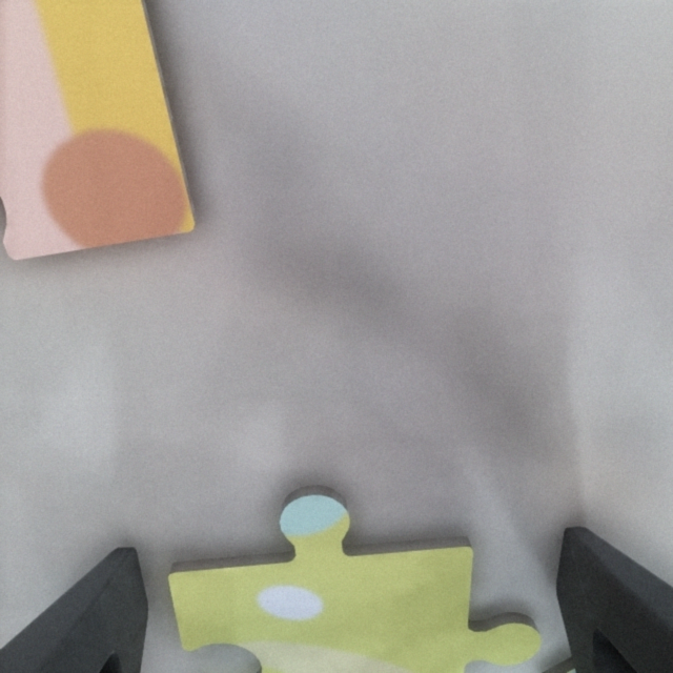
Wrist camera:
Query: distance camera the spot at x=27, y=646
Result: About 7.7 cm.
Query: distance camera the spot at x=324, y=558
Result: About 10.4 cm.
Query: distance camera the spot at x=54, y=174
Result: About 7.6 cm.
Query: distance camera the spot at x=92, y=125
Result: About 7.4 cm.
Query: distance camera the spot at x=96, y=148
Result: About 7.5 cm.
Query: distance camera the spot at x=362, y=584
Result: About 10.7 cm.
